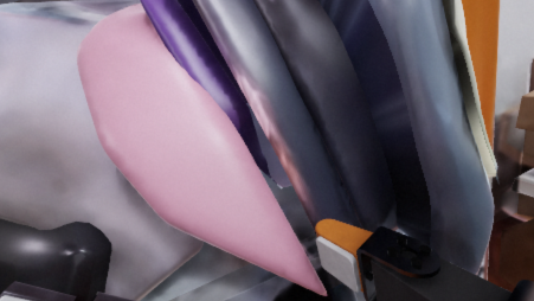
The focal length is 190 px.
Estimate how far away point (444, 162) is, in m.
0.111
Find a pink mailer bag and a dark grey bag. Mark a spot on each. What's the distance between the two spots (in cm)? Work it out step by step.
Pink mailer bag: at (161, 141), depth ≈ 11.1 cm
Dark grey bag: at (351, 125), depth ≈ 13.8 cm
Difference in the image plane ≈ 12.4 cm
Depth difference = 13.8 - 11.1 = 2.7 cm
Straight-line distance = sqrt(difference in the image plane^2 + depth difference^2) = sqrt(12.4^2 + 2.7^2) = 12.7 cm
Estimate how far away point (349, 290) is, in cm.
22.4
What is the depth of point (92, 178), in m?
0.152
